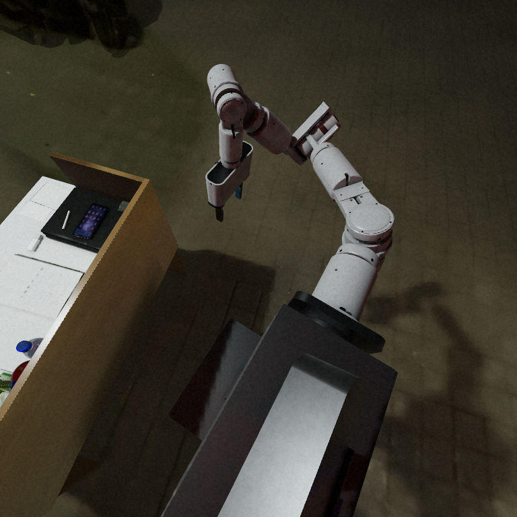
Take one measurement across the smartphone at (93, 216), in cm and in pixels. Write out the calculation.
Real span: about 16.4 cm
Edge pixels: (80, 237), (101, 205)
Apparent span = sqrt((101 - 80)^2 + (237 - 205)^2) = 38 px
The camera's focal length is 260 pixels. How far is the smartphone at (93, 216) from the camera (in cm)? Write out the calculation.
Distance = focal length * real span / apparent span = 260 * 16.4 / 38 = 112.2 cm
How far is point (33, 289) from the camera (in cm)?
97.0
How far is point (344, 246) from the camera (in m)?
0.51
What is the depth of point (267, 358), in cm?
33.7
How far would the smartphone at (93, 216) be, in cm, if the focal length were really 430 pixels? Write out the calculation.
Distance = focal length * real span / apparent span = 430 * 16.4 / 38 = 185.6 cm
